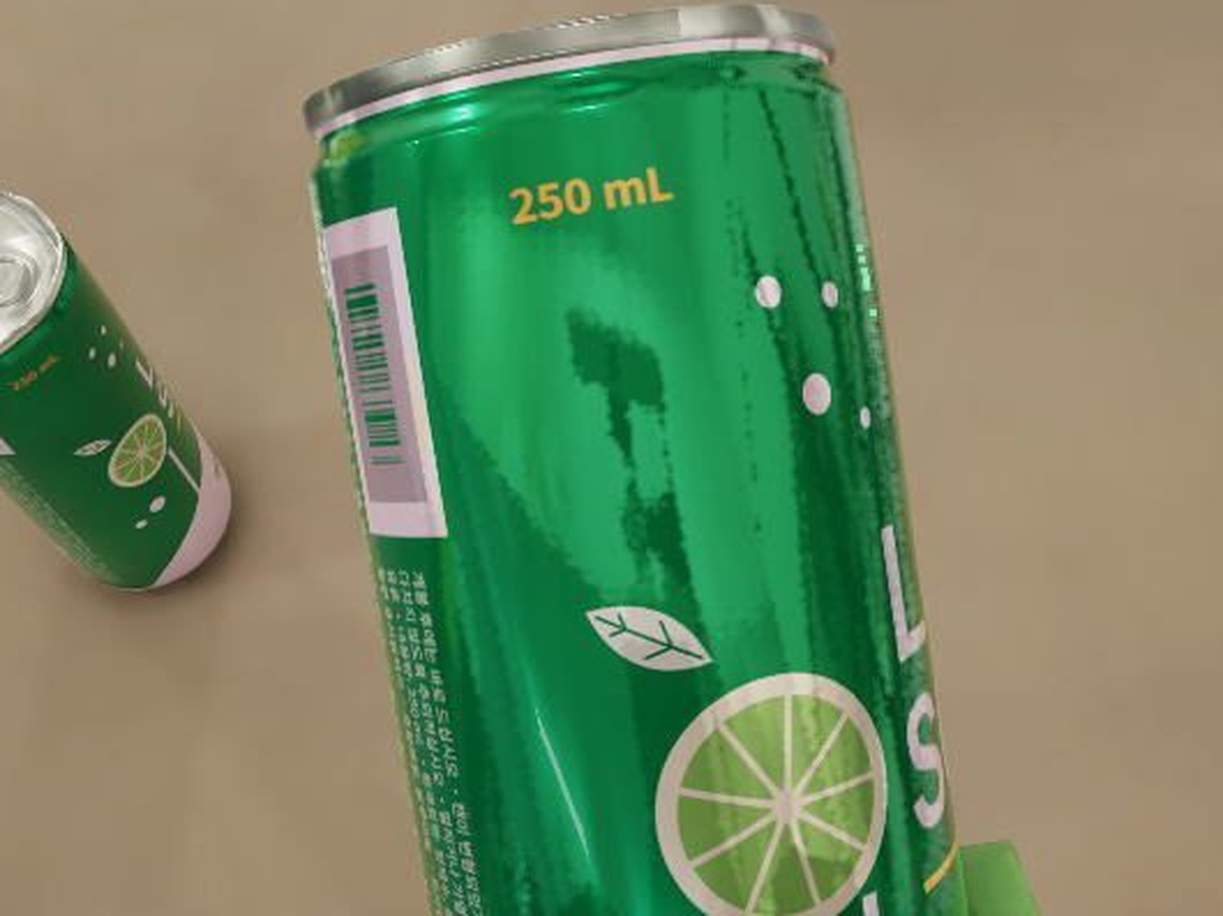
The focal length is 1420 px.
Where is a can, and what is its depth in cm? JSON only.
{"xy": [647, 181], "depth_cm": 11.2}
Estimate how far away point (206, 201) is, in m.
0.509
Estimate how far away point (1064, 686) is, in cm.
41.4
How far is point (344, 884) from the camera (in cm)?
39.6
